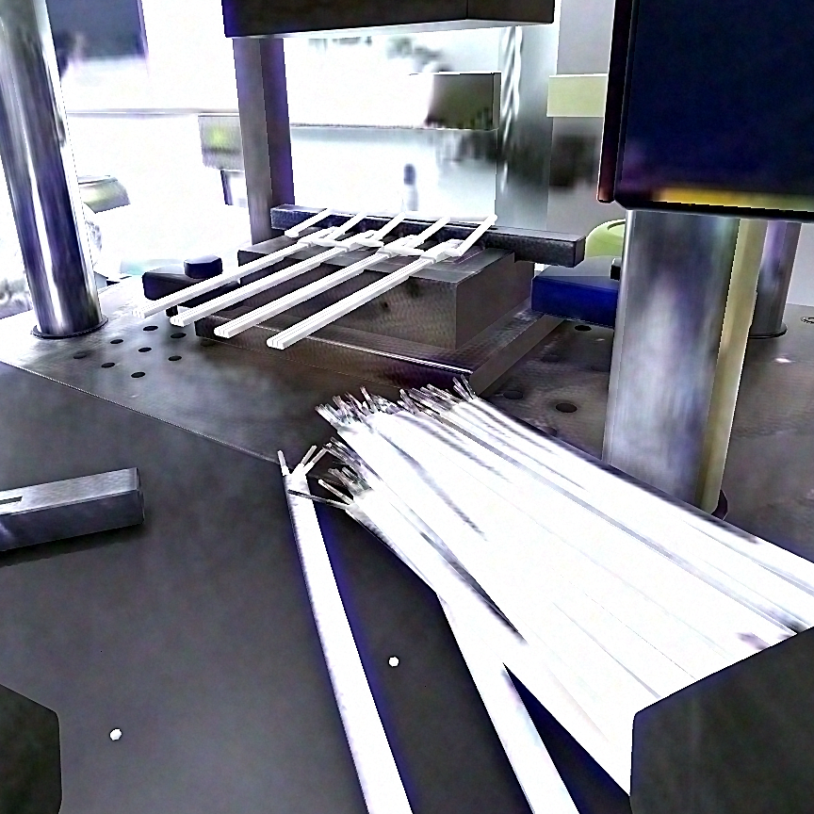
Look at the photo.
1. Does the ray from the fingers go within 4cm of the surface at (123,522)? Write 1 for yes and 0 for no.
0
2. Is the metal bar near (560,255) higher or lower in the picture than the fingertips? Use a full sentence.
In the picture, the metal bar near (560,255) appears higher than the fingertips.
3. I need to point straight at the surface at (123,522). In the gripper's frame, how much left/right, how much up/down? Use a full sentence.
It's 8.0cm to the left and 3.3cm down in the gripper's frame.
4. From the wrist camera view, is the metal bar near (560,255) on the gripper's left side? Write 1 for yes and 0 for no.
0
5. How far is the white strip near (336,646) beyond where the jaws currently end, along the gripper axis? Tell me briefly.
That'd be 10.7cm.
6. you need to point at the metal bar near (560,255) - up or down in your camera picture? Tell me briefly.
Shift up.
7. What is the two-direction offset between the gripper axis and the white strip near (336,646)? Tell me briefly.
Shift 0.3cm to the left and 4.7cm down.
